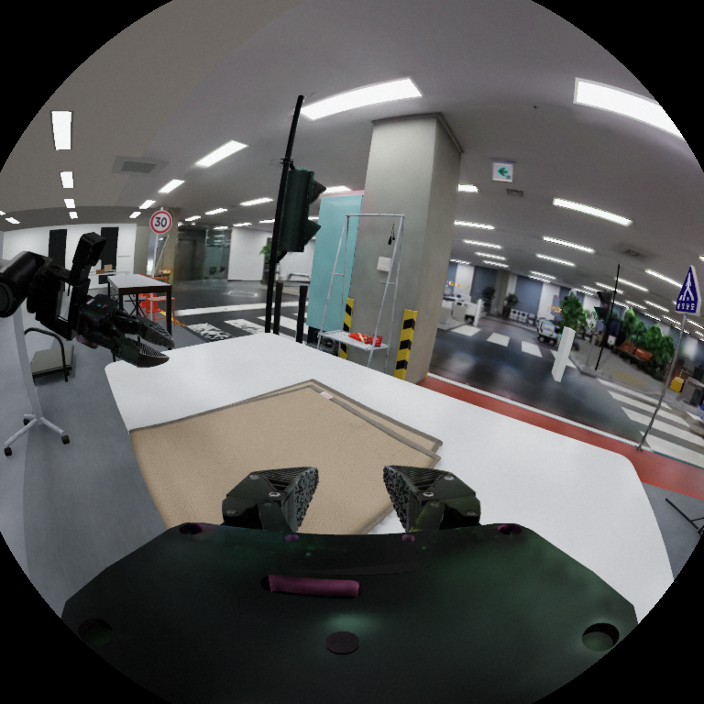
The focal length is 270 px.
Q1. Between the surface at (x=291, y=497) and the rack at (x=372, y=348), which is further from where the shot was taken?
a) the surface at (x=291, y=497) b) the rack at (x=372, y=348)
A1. b)

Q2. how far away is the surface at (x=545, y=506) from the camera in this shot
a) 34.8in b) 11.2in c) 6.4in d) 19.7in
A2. b)

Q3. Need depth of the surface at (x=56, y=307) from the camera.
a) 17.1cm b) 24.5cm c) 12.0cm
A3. b)

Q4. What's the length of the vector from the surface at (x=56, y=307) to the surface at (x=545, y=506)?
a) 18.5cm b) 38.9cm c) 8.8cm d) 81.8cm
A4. d)

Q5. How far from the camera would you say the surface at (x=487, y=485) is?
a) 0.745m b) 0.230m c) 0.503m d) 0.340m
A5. d)

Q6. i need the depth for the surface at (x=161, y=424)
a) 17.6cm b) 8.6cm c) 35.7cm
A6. c)

